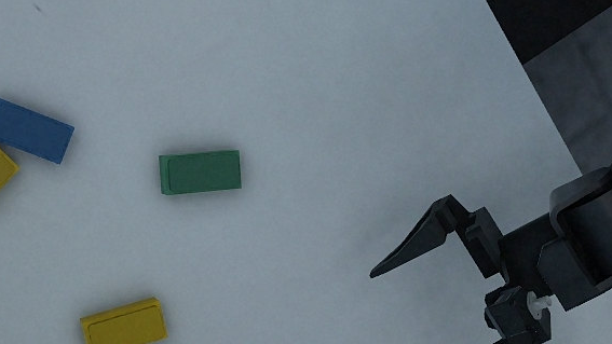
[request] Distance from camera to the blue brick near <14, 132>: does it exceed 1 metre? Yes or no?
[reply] no
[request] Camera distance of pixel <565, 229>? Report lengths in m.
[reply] 0.840
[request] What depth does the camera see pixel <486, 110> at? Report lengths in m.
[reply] 1.002
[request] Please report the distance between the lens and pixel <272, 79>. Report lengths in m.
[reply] 0.930
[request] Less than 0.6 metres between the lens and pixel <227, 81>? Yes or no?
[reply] no
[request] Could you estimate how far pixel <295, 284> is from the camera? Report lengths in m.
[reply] 0.947
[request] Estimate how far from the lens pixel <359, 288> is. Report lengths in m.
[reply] 0.969
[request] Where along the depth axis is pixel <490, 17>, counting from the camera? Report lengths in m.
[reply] 0.998
